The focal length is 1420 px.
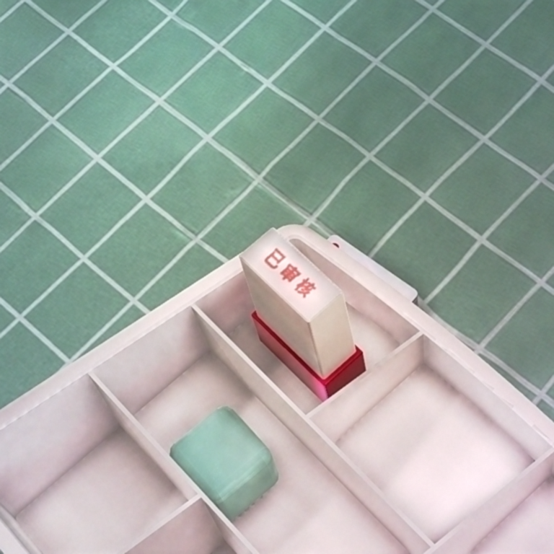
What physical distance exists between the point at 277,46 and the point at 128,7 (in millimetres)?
95

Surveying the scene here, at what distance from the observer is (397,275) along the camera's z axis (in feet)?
2.339

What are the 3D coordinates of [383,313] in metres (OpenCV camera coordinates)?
(0.036, 0.012, 0.484)

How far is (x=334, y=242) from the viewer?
0.711 meters

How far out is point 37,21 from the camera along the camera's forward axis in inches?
32.19

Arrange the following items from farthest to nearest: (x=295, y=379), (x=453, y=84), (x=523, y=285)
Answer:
(x=453, y=84), (x=523, y=285), (x=295, y=379)

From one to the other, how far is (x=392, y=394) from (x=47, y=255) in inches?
12.24

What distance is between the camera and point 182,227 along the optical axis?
2.436 feet

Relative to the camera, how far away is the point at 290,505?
0.470m

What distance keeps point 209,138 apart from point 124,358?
31.6 cm

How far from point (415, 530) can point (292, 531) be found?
0.179ft

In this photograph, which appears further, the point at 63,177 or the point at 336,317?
the point at 63,177

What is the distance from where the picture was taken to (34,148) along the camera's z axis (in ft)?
2.549

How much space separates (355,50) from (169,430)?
0.346 metres

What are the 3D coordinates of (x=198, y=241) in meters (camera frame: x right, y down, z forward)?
(-0.041, -0.019, 0.737)

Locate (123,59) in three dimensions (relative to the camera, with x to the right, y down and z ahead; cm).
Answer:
(-8.6, -12.2, 79.8)

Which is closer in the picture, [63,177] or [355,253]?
[355,253]

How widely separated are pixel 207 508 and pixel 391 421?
76 mm

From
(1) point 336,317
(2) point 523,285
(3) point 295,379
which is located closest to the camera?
(1) point 336,317

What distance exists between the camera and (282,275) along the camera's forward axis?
43.8 centimetres

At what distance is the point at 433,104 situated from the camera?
0.754 metres

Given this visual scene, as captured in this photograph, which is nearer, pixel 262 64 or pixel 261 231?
pixel 261 231

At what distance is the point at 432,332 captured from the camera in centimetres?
46.7
